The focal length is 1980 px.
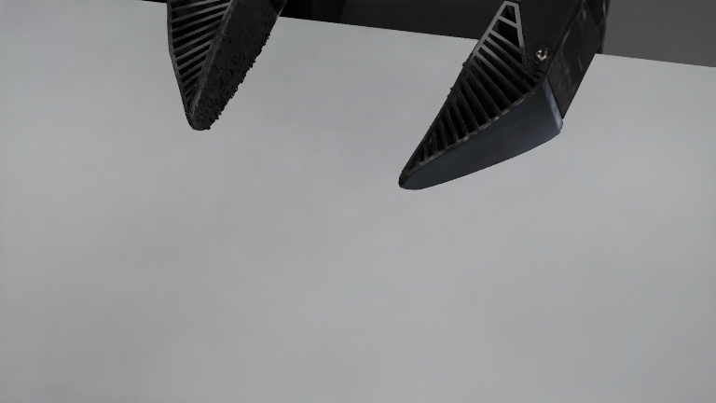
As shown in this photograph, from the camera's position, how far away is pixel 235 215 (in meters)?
0.831

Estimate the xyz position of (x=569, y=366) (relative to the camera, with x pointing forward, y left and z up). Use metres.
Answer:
(0.778, -0.083, -0.065)

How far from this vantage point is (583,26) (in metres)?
0.623

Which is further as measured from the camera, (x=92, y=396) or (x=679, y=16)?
(x=679, y=16)

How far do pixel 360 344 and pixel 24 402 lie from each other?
13.3cm

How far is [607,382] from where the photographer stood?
0.773 m

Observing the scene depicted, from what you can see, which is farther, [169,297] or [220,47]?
[169,297]

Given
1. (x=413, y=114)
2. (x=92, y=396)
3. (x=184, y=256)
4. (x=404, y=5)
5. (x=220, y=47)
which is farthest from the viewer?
(x=404, y=5)

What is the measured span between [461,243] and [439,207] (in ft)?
0.072

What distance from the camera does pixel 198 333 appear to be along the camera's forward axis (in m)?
0.786

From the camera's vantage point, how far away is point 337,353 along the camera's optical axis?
781 millimetres

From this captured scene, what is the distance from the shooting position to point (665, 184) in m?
0.848

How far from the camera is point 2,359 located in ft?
2.544

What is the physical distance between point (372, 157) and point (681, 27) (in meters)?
1.264

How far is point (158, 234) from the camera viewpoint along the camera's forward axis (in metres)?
0.822

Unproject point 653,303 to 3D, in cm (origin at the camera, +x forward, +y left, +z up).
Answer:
(80.1, -11.9, -4.1)

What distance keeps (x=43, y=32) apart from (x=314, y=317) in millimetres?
211

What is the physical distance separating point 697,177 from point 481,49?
0.258m

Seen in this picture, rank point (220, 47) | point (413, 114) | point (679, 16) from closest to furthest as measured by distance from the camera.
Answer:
point (220, 47), point (413, 114), point (679, 16)

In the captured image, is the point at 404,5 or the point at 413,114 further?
the point at 404,5

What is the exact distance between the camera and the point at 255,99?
879 millimetres

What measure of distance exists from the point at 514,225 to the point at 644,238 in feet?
0.179

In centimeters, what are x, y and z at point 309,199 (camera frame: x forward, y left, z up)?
(83.8, 2.0, 0.1)
